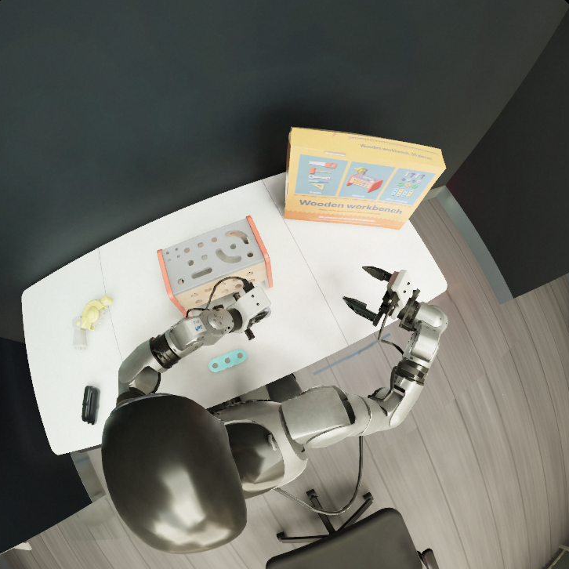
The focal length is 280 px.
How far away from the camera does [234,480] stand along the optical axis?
17.0 centimetres

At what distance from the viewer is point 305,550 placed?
69.2cm

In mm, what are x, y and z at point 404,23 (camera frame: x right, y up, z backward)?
(324, 708, -460)

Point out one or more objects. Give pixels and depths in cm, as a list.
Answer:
- teal strip (223, 364): 68.5 cm
- cardboard toy box (394, 170): 58.6 cm
- toy workbench (179, 254): 61.5 cm
- black container (92, 407): 61.3 cm
- office chair (353, 564): 65.5 cm

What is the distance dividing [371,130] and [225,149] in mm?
555

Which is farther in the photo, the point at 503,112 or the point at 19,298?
the point at 503,112

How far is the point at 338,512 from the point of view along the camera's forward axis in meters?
0.335

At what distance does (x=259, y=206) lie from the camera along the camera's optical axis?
85.0 centimetres

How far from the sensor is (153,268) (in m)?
0.765

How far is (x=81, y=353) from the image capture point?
2.178ft

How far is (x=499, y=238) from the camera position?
141.6cm

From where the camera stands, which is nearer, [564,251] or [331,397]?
[331,397]

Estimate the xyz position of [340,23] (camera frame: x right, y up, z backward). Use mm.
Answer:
(134, 622, -441)

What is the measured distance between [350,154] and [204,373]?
640 millimetres

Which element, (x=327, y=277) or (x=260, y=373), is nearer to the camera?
(x=260, y=373)

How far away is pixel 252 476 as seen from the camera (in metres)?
0.273

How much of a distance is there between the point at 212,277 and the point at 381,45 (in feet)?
2.539

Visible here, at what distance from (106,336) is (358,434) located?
716 mm
